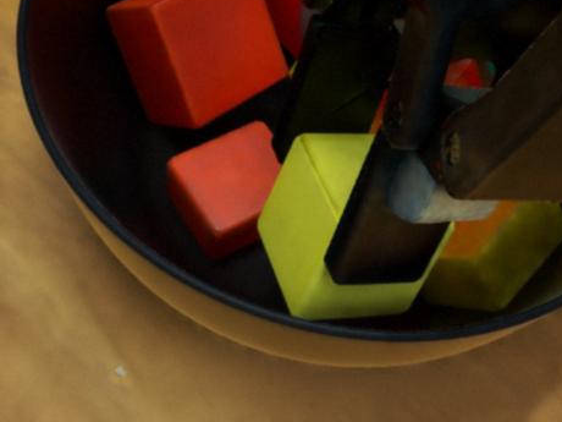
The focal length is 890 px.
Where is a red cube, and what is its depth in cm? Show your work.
Location: (222, 53)
Edge pixels: (129, 74), (269, 18)
Span in the image = √((269 − 129)² + (74 − 18)²) = 151 px
True span ≈ 4.5 cm
Depth = focal length × true span / span in the image = 890 × 4.5 / 151 = 26.5 cm
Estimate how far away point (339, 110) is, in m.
0.21
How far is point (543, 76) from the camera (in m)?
0.12
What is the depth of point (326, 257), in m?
0.19
